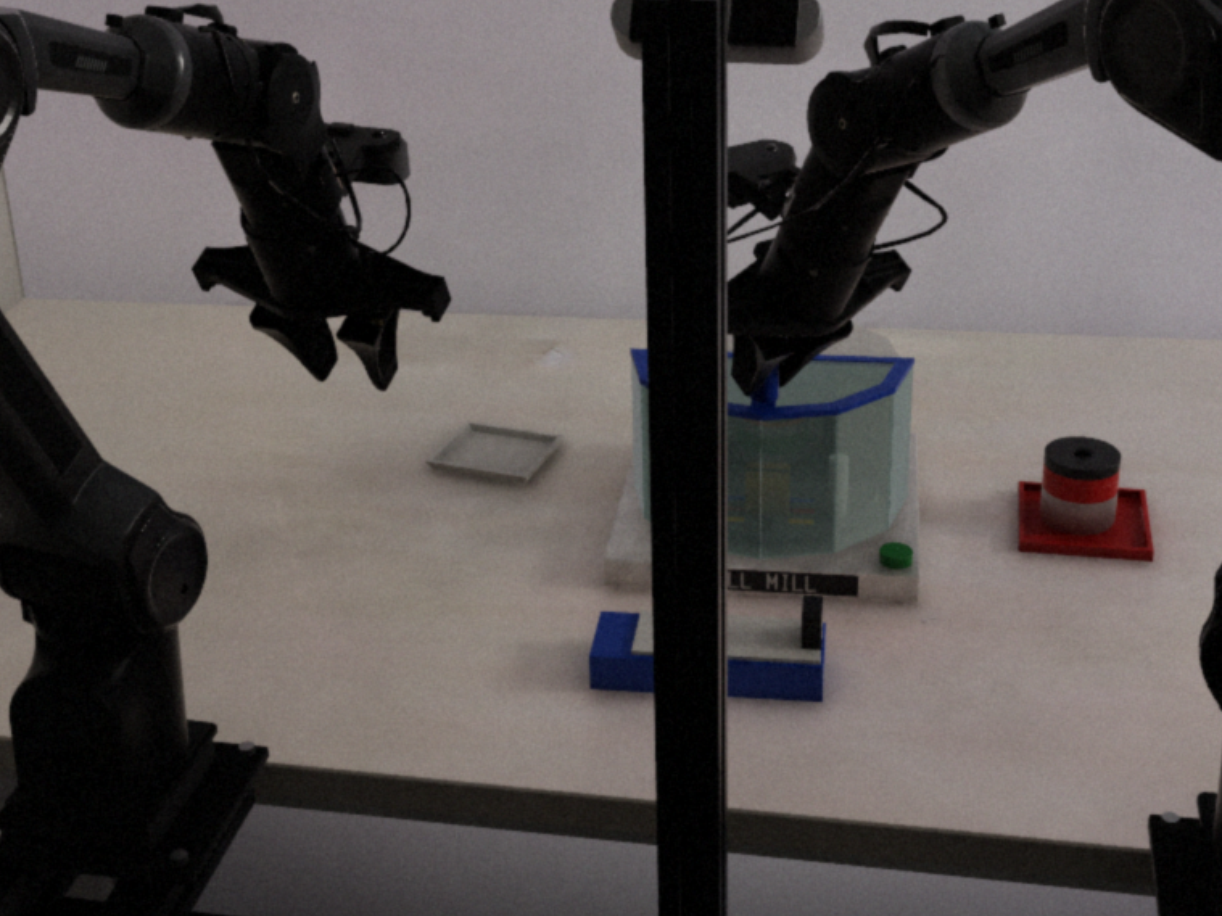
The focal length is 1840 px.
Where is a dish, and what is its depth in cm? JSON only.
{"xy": [499, 456], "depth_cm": 141.1}
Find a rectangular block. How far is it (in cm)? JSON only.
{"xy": [781, 667], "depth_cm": 110.2}
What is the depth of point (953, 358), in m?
1.57
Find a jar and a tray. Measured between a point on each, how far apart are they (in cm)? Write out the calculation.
Jar: at (1092, 503), depth ~ 126.7 cm
Tray: at (1119, 540), depth ~ 127.2 cm
Offset across the image ~ 3.3 cm
Depth offset = 127.2 - 126.7 = 0.5 cm
Total distance = sqrt(offset across the image**2 + depth offset**2) = sqrt(3.3**2 + 0.5**2) = 3.3 cm
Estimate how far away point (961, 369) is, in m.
1.54
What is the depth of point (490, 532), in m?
1.31
